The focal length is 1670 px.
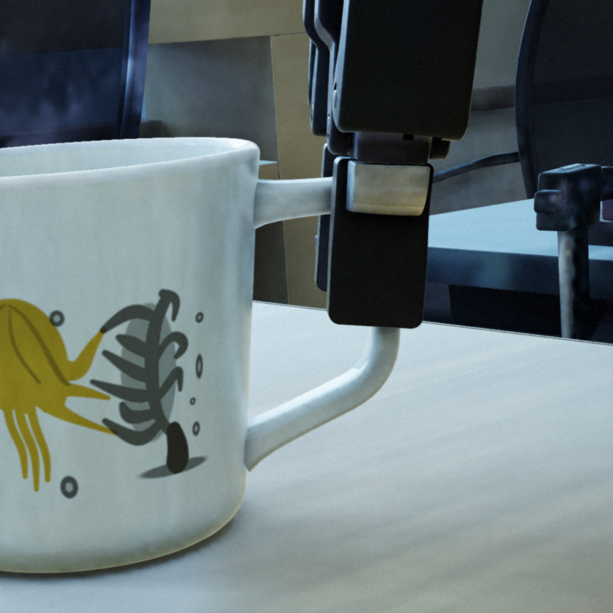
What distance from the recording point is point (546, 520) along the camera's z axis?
38.6 centimetres

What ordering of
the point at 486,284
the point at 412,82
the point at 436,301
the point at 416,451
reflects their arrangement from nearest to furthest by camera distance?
the point at 412,82 → the point at 416,451 → the point at 486,284 → the point at 436,301

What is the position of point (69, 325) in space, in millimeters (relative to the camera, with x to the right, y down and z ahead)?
(-50, 4, 348)

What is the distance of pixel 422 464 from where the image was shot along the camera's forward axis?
440 millimetres

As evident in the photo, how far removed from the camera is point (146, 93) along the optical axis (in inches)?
92.84

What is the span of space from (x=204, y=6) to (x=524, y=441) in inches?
62.38

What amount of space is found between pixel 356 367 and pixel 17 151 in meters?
0.105

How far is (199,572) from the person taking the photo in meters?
0.366

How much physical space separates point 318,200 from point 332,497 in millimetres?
79

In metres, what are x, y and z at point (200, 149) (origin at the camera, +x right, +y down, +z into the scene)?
(-0.026, -0.039, 0.414)

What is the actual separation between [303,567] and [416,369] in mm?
197

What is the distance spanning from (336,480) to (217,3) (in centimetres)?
161.4

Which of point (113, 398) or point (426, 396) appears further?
point (426, 396)

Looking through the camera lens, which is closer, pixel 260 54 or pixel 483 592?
pixel 483 592

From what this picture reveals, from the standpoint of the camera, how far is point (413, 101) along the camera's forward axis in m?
0.339

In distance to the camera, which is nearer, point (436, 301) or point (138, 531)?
point (138, 531)

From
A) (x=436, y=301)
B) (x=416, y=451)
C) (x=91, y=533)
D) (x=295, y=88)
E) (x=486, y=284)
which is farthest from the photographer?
(x=436, y=301)

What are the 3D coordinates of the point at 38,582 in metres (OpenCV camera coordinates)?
(-0.059, 0.061, 0.366)

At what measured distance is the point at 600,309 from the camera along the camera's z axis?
869 mm

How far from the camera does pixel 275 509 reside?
40.9 centimetres

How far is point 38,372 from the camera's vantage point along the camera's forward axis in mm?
350

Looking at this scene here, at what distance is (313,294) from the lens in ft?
6.904

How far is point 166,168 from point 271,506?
103 mm
